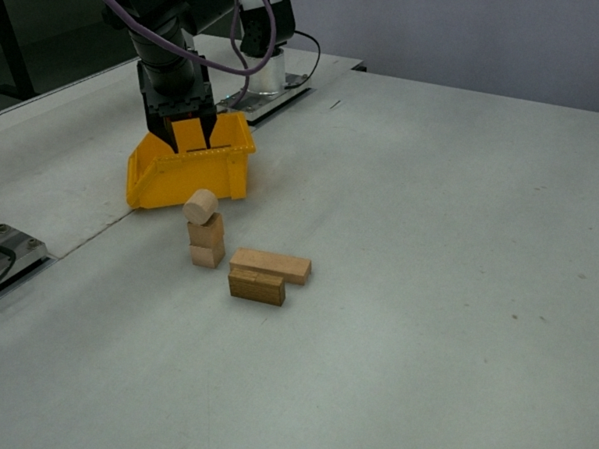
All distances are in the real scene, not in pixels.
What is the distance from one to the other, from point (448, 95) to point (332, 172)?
1.203 feet

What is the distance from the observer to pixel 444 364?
0.50 meters

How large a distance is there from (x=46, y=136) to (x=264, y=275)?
586 mm

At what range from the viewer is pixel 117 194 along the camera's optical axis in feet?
2.50

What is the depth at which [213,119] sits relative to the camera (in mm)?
693

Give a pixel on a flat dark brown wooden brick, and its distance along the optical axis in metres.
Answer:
(238,281), 0.565 metres

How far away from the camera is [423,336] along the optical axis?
1.725 ft

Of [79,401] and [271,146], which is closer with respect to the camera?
[79,401]

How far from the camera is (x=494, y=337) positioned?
1.712 feet

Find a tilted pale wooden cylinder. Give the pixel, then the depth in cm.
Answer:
(204, 206), 57.5 cm

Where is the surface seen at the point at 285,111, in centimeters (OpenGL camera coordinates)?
(-2.5, 21.1, -98.3)

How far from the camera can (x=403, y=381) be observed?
483 mm

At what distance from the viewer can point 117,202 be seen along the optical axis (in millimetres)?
744

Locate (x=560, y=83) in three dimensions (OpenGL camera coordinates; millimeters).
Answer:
(488, 265, -988)

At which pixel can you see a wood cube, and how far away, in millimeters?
(197,252), 612 millimeters

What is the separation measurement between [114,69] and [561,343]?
107.0cm

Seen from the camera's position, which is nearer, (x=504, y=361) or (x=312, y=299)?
(x=504, y=361)

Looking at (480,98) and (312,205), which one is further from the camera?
(480,98)

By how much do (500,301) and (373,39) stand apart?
76.6 cm

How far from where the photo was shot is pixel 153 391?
1.587 ft
